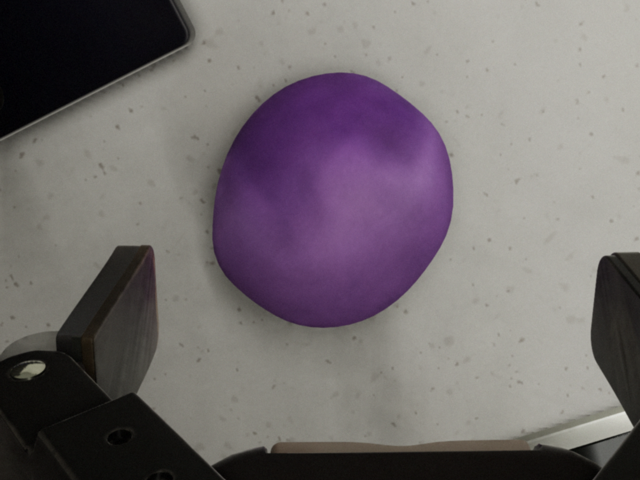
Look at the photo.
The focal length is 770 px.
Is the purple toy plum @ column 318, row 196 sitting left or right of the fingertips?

Left.

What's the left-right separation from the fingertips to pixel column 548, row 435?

Right by 0.076 meters.

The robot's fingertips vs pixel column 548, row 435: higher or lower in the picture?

Higher.

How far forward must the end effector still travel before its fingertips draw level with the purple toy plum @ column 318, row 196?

0.064 meters.

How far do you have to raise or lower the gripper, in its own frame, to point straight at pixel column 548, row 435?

Down by 0.127 meters.

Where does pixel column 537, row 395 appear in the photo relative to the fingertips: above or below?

Below.

